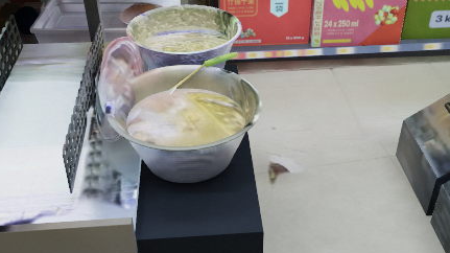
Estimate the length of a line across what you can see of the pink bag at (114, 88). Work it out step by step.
Physical size ≈ 8.4 cm
Endpoints: (98, 85), (133, 92)
Size in pixels = sqrt((133 - 98)^2 + (92 - 85)^2) = 36 px
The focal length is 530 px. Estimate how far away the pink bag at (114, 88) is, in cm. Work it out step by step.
Distance = focal length * physical size / size in pixels = 530 * 8.4 / 36 = 123.7 cm
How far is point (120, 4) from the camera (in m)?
2.061
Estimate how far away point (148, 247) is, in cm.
112.0
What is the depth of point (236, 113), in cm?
128.8
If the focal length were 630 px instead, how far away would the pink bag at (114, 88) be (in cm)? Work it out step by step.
Distance = focal length * physical size / size in pixels = 630 * 8.4 / 36 = 147.0 cm
